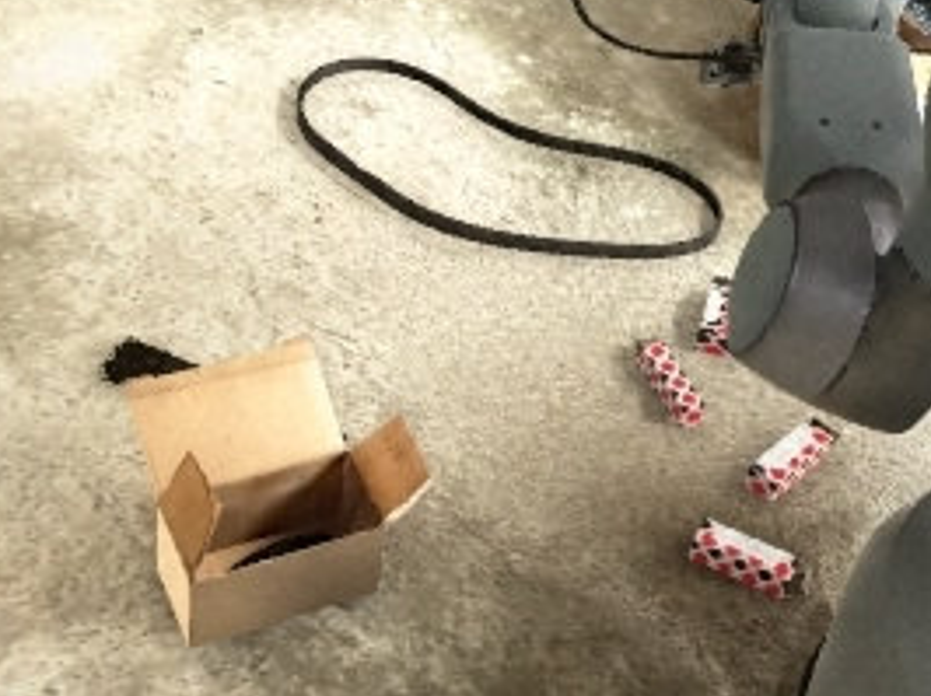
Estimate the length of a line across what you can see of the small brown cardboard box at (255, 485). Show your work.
Physical span ≈ 19.2 cm
Edge pixels: (157, 515), (412, 438)
Span in pixels = √((412 - 157)² + (515 - 438)²) = 266 px
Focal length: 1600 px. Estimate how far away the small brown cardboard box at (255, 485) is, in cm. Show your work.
Distance from the camera = focal length × physical span / span in pixels = 1600 × 19.2 / 266 = 115.5 cm
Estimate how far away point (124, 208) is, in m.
1.525
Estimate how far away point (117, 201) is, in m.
1.531
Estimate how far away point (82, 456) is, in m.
1.271
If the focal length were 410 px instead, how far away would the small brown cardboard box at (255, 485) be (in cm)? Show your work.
Distance from the camera = focal length × physical span / span in pixels = 410 × 19.2 / 266 = 29.6 cm
